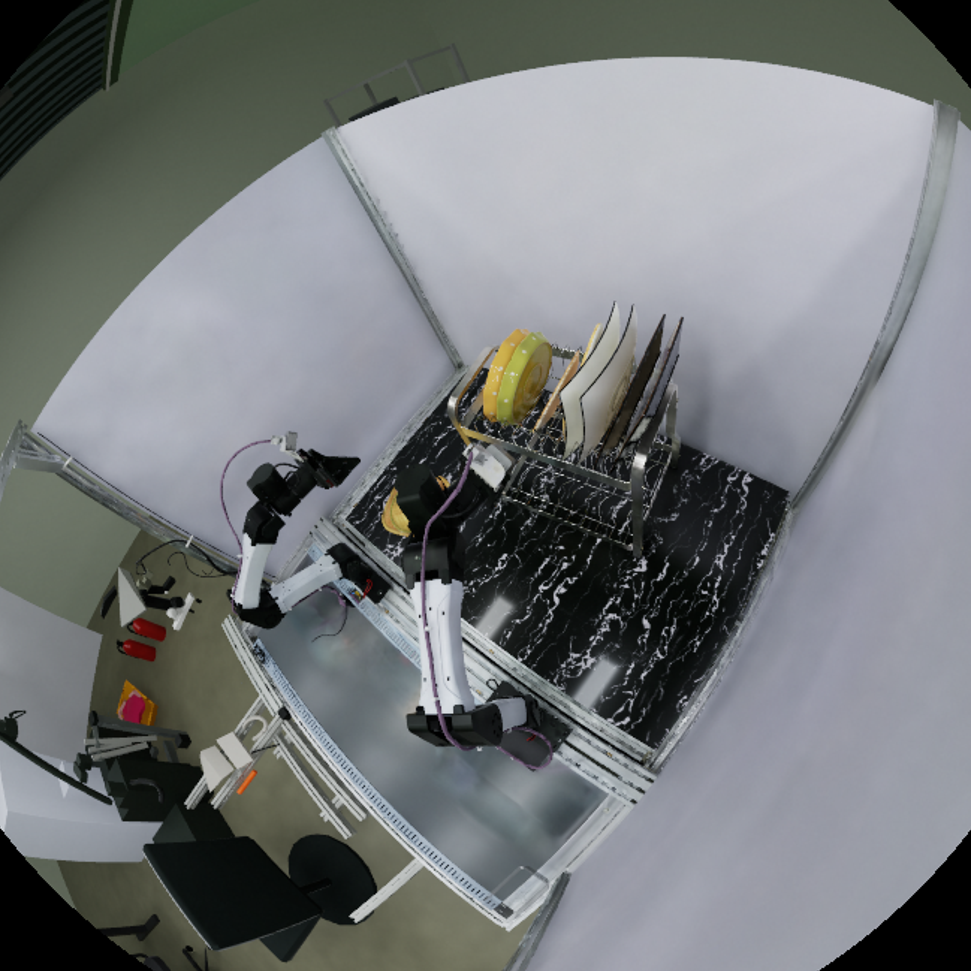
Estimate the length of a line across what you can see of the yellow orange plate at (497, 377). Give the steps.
Real size ≈ 17.5 cm
Edge pixels: (486, 417), (516, 329)
Apparent size = √((516 - 486)² + (417 - 329)²) = 93 px
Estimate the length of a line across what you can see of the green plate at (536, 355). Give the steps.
Real size ≈ 18.4 cm
Edge pixels: (509, 423), (540, 332)
Apparent size = √((540 - 509)² + (423 - 332)²) = 96 px
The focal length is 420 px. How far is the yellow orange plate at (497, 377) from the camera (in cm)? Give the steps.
Distance from the camera = focal length × real size / apparent size = 420 × 17.5 / 93 = 79.0 cm
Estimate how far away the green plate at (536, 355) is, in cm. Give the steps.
Distance from the camera = focal length × real size / apparent size = 420 × 18.4 / 96 = 80.5 cm
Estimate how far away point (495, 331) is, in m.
1.233
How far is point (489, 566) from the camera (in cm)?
106.2
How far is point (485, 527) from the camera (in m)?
1.127
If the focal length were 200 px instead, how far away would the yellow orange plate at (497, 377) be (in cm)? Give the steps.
Distance from the camera = focal length × real size / apparent size = 200 × 17.5 / 93 = 37.6 cm
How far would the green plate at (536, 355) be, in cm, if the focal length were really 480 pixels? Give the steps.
Distance from the camera = focal length × real size / apparent size = 480 × 18.4 / 96 = 92.0 cm
